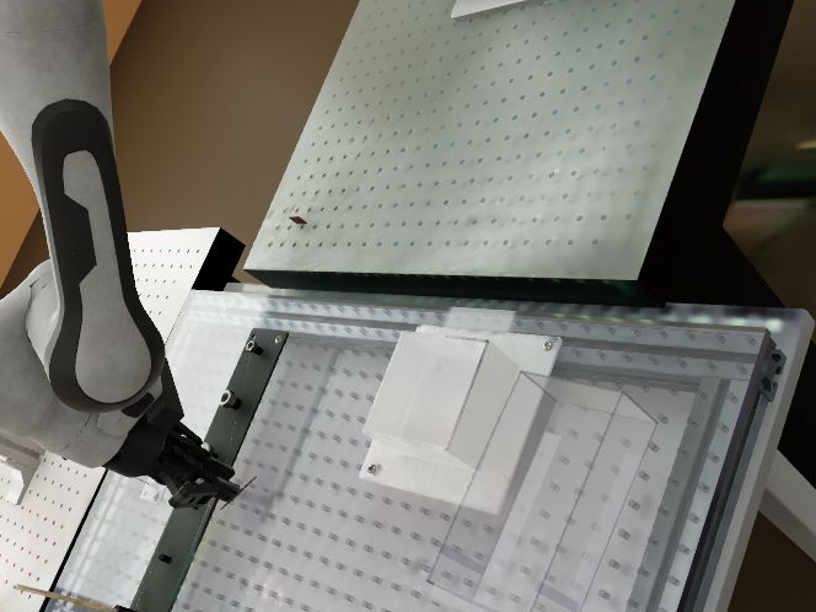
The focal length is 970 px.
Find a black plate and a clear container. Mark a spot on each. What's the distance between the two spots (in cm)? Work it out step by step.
Black plate: at (183, 525), depth ≈ 112.6 cm
Clear container: at (525, 574), depth ≈ 79.8 cm
Offset across the image ≈ 32.6 cm
Depth offset = 112.6 - 79.8 = 32.8 cm
Straight-line distance = √(offset across the image² + depth offset²) = √(32.6² + 32.8²) = 46.2 cm
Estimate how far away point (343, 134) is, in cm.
122.0
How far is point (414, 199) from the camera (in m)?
1.069
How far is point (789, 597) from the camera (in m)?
1.388
